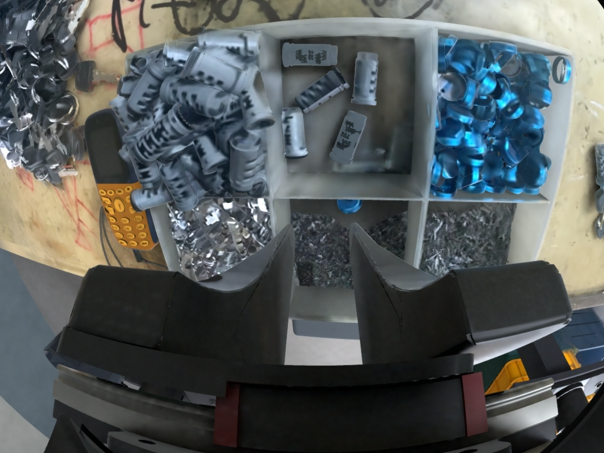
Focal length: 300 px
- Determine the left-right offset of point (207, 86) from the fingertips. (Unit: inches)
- Roughly 2.0 in to the left.
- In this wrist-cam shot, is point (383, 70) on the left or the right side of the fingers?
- Pretty sure it's right.
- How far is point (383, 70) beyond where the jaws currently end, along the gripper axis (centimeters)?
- 7.6 cm in the pointing direction.
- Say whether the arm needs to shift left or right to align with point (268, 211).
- I'd say left.
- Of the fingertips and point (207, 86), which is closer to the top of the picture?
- Point (207, 86) is nearer the top of the picture than the fingertips.
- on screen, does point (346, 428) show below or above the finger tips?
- Point (346, 428) appears below the finger tips in the photo.
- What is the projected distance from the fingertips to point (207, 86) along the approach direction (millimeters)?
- Roughly 30 mm ahead of the tips.
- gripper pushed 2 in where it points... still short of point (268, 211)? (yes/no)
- no
